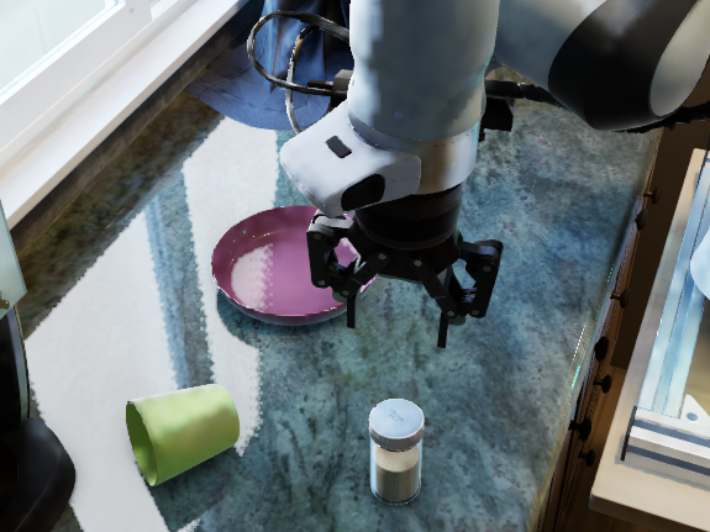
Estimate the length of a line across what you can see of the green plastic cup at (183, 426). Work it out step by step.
True span: about 6.8 cm
Opposite edges: (171, 391), (196, 465)
Span in the image = sqrt((196 - 171)^2 + (465 - 391)^2) = 78 px
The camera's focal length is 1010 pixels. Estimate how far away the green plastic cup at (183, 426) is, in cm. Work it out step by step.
Distance from the camera = focal length * true span / span in the image = 1010 * 6.8 / 78 = 88.1 cm
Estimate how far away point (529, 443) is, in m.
0.920
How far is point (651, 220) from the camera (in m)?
1.939
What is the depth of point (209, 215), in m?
1.195
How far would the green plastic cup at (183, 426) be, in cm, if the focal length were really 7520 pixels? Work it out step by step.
Distance from the camera = focal length * true span / span in the image = 7520 * 6.8 / 78 = 655.6 cm
